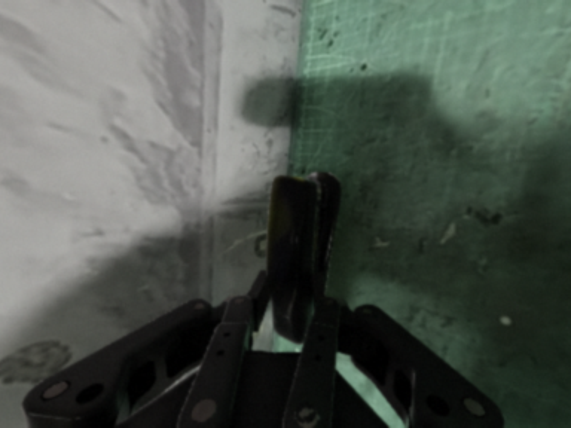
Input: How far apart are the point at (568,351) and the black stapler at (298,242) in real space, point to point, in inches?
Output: They're about 6.4 inches apart.
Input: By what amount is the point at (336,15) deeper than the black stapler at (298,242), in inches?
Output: That's about 1.7 inches.
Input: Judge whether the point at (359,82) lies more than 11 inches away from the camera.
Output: nope
